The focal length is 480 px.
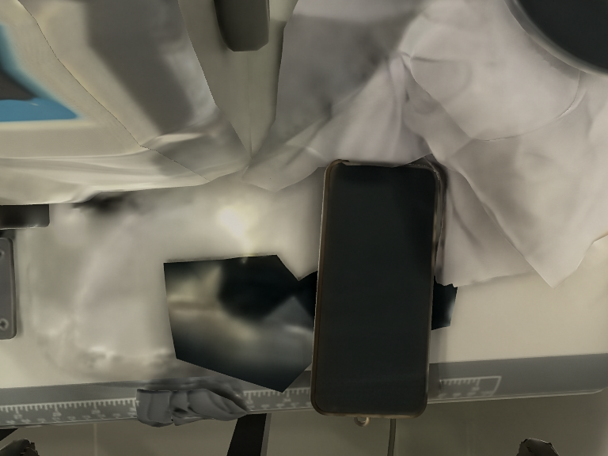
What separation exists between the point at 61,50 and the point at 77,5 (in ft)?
0.04

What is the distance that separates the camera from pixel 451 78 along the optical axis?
247mm

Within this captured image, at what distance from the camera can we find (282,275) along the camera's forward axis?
1.016 ft

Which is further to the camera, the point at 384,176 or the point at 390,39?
the point at 384,176

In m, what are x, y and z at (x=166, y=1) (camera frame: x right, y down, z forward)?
(-0.032, -0.053, 0.112)

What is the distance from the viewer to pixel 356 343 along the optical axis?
0.29m

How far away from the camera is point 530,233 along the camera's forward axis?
25.9 cm

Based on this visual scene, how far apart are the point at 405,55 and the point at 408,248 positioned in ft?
0.37

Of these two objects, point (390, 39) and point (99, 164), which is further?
point (390, 39)

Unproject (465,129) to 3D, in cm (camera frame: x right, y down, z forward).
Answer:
(8.6, -5.2, 25.4)

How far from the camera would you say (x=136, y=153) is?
179 millimetres

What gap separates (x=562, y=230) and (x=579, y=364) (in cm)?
11.8

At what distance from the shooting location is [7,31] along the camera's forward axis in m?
0.10

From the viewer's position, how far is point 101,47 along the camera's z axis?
0.12 metres

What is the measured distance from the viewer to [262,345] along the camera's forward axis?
12.04 inches

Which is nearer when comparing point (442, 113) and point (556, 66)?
point (556, 66)
